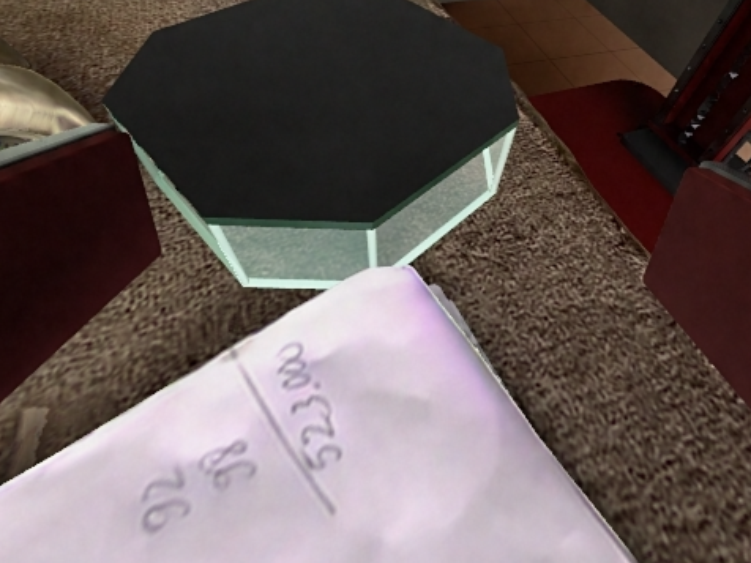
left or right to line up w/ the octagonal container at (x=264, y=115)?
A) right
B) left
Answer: B
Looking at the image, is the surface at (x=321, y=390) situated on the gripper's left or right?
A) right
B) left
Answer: B
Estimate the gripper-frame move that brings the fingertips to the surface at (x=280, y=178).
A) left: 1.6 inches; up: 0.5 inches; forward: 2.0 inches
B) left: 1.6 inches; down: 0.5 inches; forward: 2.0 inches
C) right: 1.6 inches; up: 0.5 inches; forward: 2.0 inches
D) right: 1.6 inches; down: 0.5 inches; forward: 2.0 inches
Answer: B
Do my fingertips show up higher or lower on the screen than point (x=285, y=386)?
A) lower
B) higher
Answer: B
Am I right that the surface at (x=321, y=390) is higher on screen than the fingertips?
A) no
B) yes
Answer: A
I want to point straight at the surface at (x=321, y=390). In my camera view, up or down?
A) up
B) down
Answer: B
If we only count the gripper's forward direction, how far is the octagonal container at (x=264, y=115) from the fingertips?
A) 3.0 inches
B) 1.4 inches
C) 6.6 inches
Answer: A
